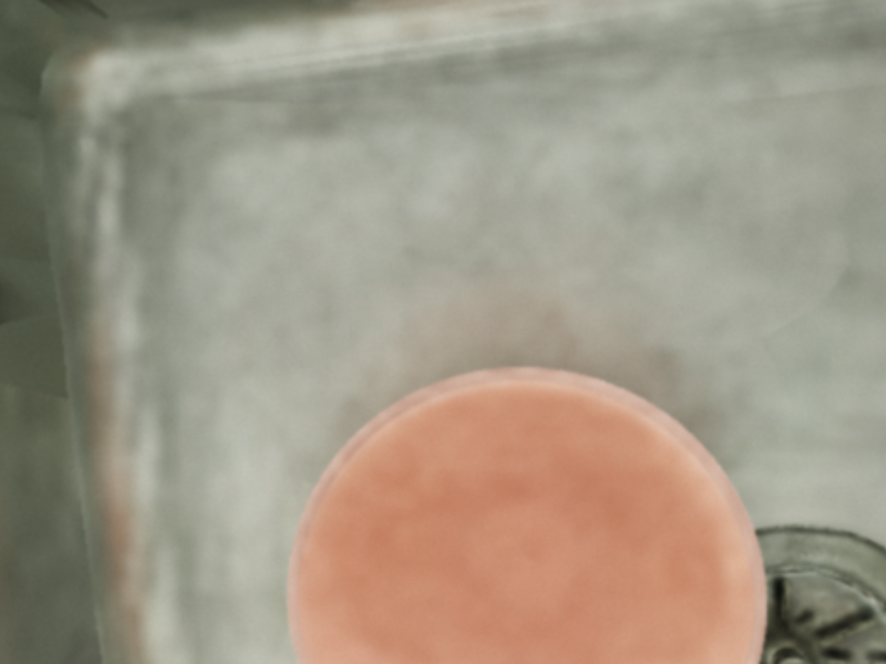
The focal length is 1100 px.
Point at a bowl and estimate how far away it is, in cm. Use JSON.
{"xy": [478, 543], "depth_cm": 41.7}
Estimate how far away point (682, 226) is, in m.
0.396
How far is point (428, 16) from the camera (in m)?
0.393
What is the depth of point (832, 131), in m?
0.383
